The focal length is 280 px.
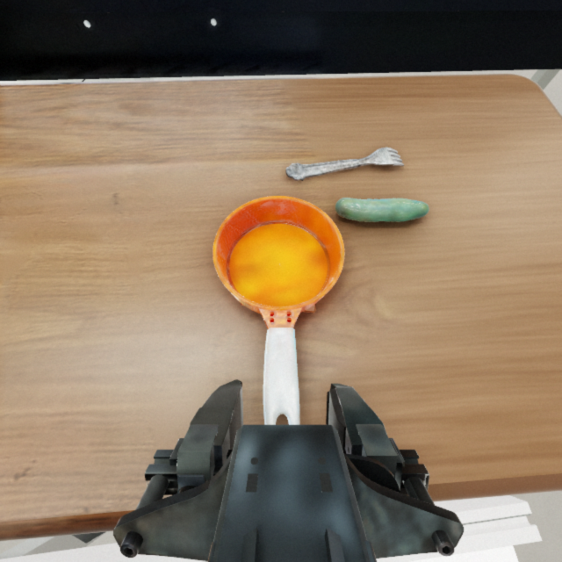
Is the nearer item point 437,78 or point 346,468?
point 346,468

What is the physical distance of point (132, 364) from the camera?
0.614ft

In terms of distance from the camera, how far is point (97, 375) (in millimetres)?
184

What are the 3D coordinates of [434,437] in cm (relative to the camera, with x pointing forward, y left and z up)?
(17.3, -9.4, -9.7)

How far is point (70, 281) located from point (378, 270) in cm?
23.5

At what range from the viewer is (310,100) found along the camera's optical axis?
0.304 metres

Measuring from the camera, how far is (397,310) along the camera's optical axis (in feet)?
0.679

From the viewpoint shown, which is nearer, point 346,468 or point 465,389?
point 346,468

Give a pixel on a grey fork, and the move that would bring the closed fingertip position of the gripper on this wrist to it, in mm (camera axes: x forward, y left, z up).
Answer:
(386, 156), offset (115, -96, 178)

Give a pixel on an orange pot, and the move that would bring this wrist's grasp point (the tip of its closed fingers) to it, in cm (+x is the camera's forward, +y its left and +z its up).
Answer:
[278, 274], offset (6.8, 0.4, 6.8)

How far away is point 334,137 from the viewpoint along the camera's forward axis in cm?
28.1

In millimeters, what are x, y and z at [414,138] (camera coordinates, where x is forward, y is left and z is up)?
(283, -134, 144)

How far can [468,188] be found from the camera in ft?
0.843

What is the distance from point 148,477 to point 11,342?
0.168 m

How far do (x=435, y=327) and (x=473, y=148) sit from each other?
0.198m

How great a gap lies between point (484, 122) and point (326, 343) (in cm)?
29.5

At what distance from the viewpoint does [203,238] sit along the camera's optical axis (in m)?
0.229

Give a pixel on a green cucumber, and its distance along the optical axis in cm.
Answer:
(378,212), 22.4 cm

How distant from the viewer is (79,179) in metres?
0.252

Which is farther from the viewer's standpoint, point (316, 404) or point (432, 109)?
point (432, 109)
